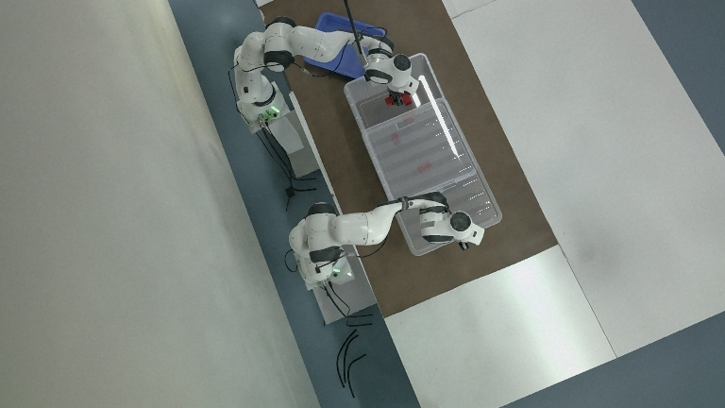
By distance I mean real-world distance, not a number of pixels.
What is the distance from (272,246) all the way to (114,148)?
1.510 metres

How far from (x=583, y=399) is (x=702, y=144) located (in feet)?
4.607

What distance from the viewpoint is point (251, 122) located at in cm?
288.6

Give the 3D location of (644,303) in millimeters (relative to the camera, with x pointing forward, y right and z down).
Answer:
(2408, 1141, 403)

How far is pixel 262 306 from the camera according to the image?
2.961m

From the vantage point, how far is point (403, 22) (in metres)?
2.790

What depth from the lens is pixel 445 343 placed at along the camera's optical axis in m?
2.477

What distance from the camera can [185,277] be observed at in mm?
2145

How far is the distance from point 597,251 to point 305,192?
1.668m

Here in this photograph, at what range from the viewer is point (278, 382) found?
2.689 metres

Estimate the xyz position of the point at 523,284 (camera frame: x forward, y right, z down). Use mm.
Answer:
(2484, 672, 337)

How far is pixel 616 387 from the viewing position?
3.045 meters

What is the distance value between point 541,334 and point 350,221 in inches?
40.09

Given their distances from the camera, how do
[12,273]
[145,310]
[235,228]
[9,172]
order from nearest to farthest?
1. [12,273]
2. [9,172]
3. [145,310]
4. [235,228]

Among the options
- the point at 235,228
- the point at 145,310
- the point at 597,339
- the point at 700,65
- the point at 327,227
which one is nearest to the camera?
the point at 145,310

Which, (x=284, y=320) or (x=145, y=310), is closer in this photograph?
(x=145, y=310)

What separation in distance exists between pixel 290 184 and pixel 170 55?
38.48 inches

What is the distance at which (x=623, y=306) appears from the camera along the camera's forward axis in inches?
95.11

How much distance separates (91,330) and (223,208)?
1620 millimetres

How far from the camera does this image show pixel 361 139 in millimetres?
2702

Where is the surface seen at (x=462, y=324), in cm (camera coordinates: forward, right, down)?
(248.4, 41.6, 50.3)

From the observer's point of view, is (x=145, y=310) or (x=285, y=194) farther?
(x=285, y=194)

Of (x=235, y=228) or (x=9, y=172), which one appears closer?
(x=9, y=172)
